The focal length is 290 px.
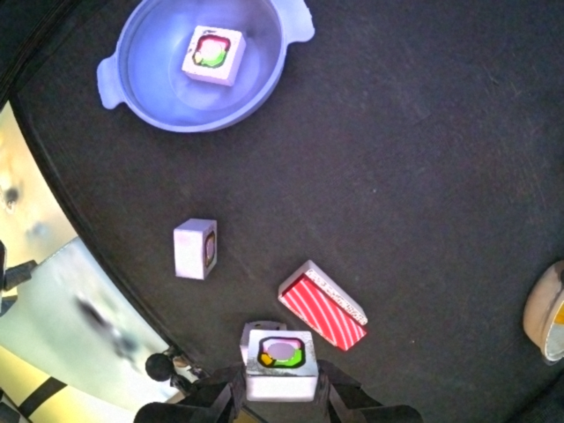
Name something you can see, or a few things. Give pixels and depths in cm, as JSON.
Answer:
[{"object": "white sushi slice", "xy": [278, 359], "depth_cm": 13.8}]

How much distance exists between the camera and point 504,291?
0.778 ft

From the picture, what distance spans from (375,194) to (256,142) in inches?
4.10

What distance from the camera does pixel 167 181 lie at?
225 millimetres

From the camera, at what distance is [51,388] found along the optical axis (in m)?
0.770

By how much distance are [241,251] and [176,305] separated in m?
0.086

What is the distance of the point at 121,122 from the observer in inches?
8.51

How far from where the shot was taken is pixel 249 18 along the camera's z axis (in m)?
0.188

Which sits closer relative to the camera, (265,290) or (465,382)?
(265,290)

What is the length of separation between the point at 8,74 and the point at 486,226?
0.531 metres

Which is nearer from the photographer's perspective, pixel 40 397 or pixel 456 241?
pixel 456 241

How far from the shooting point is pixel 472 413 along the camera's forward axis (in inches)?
10.87

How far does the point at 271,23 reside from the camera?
17.8 cm

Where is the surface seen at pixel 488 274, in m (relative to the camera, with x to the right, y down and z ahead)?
(0.211, 0.064, 0.234)

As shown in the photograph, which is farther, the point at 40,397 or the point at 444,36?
the point at 40,397

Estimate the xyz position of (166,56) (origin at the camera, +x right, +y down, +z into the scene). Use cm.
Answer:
(-9.6, -12.8, 20.0)

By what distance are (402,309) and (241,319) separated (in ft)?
0.492

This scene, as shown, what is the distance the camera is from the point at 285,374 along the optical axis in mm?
128
